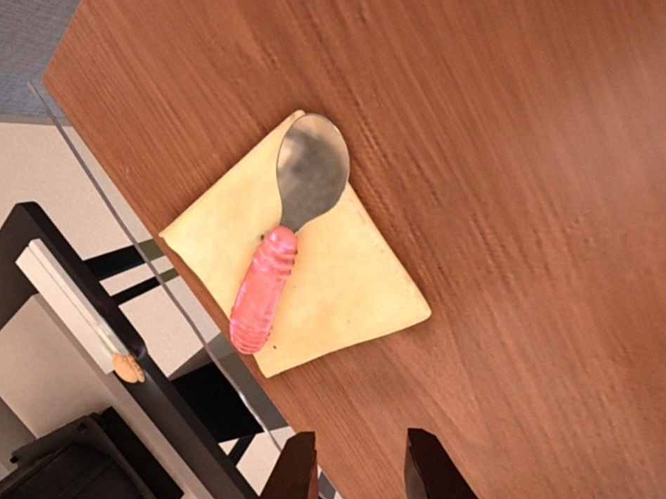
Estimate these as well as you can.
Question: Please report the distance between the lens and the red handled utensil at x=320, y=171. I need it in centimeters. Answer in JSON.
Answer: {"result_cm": 11.7}

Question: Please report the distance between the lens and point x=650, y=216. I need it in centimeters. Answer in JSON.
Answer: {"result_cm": 9.3}

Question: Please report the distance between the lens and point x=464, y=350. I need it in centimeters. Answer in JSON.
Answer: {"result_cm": 13.2}

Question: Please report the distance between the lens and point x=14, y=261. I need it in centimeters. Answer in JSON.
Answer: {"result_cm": 25.0}

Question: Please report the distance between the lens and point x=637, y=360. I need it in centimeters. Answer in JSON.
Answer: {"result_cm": 10.9}

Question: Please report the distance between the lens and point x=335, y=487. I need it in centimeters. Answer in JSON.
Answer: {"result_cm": 19.8}

